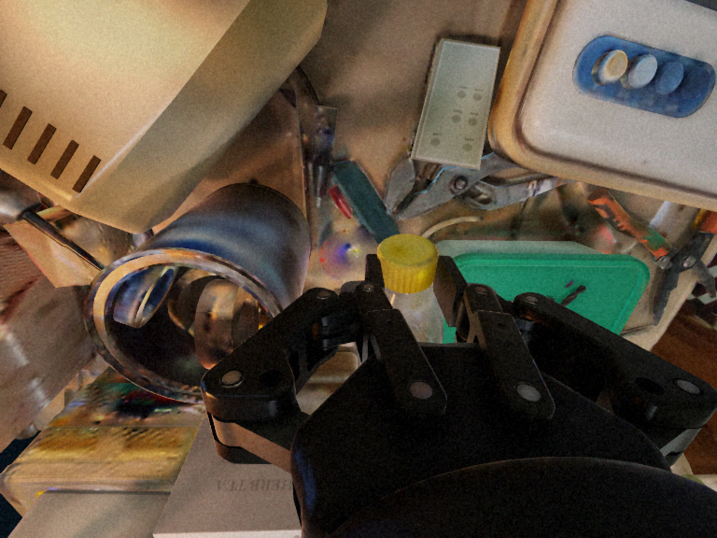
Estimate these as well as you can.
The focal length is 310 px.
So how far away from us is the surface at x=26, y=417 in this picture? A rough figure will do. Don't use digits. -> twenty-six centimetres
Any idea how far the surface at x=501, y=371 is from the pale grey remote control at x=458, y=134? A rough figure will do. Don't use digits. -> twenty centimetres
How far from the camera would you say the pale grey remote control at x=458, y=134 is? A rough figure will do. Don't use digits. -> twenty-three centimetres
In three-dimensional space, how far apart are the surface at x=26, y=417 and the surface at x=477, y=411? A rough figure will do. Don't use digits. -> thirty-seven centimetres
